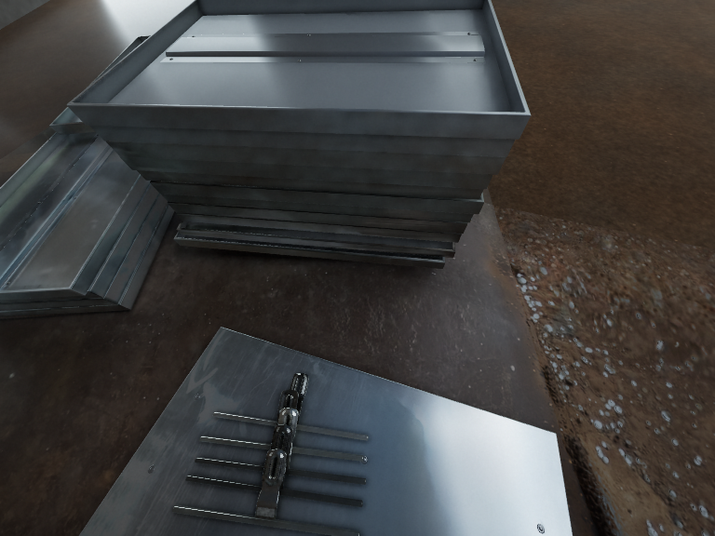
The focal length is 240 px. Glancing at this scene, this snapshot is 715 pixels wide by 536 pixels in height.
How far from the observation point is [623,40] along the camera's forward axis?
1.040 meters

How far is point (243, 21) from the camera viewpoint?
1.711 feet

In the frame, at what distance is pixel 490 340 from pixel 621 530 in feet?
0.966

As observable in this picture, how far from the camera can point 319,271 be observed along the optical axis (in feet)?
1.877

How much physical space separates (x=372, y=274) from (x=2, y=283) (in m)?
0.809

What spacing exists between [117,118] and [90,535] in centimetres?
57.7

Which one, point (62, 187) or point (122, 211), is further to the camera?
point (62, 187)

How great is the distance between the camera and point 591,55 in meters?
0.995

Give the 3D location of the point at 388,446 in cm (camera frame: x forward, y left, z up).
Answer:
(37.2, -4.9, -28.0)

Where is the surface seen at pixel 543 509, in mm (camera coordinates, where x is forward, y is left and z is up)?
(330, -259, -337)

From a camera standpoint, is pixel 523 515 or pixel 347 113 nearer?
pixel 347 113

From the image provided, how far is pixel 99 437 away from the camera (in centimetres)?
43.7

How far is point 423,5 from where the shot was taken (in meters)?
0.492

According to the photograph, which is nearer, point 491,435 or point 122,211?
point 491,435

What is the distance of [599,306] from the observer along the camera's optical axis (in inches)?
20.12

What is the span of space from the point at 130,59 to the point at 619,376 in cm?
105.5

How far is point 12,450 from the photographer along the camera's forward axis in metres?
0.437
